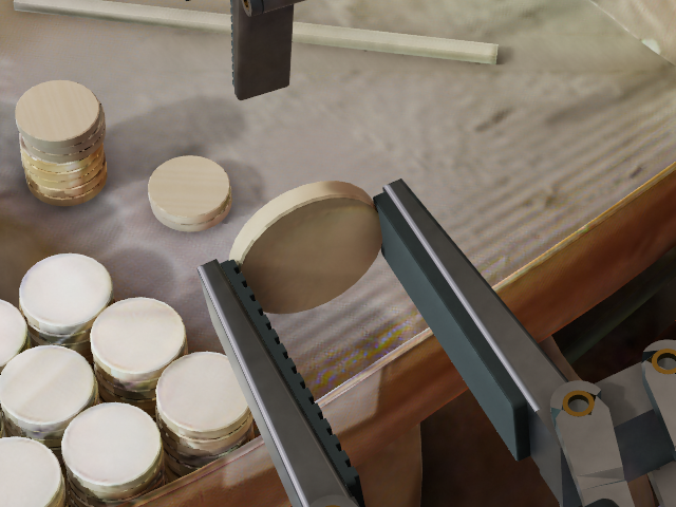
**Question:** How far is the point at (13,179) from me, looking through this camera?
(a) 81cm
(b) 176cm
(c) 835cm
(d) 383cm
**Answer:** (a) 81cm

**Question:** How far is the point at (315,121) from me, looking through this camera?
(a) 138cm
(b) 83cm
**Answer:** (b) 83cm

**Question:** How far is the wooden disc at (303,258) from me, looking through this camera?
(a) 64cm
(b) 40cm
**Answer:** (b) 40cm

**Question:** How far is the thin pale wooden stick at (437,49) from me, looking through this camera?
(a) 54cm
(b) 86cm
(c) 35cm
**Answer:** (b) 86cm

